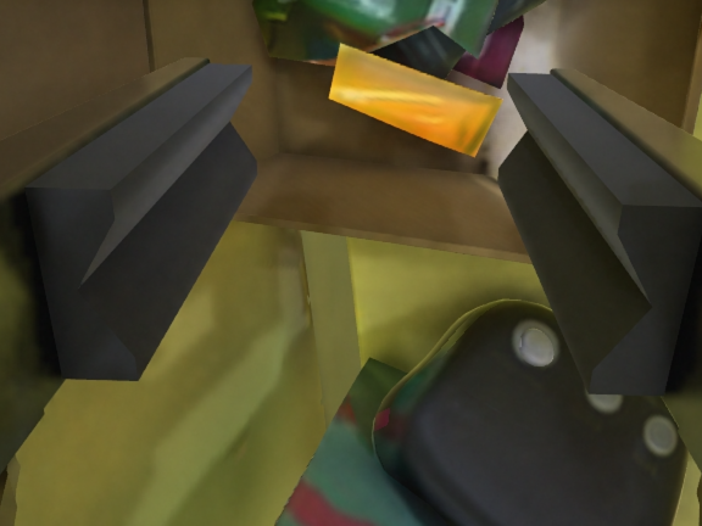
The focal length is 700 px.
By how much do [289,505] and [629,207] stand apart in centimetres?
11.5

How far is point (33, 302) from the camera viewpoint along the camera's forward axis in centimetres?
6.4

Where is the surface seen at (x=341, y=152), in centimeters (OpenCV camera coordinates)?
(-0.2, -3.0, 18.9)

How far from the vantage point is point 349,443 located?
17.6cm

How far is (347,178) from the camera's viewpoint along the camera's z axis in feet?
0.57

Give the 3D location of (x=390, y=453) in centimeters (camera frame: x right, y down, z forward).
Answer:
(0.9, 4.5, 16.5)

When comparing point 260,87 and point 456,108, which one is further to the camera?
point 260,87

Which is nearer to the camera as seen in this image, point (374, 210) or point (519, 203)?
point (519, 203)

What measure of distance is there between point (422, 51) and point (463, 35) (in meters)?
0.01

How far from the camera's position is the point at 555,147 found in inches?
3.34

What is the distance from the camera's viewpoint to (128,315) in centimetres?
7.2

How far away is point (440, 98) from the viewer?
159 mm

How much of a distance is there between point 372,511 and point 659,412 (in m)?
0.08

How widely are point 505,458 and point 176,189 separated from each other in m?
0.11

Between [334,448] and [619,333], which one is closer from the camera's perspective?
[619,333]

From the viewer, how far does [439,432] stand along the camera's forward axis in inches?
6.38

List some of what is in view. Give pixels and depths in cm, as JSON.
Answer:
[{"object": "small orange block", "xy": [357, 77], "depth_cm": 16.0}]

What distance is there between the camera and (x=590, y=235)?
8.2 centimetres
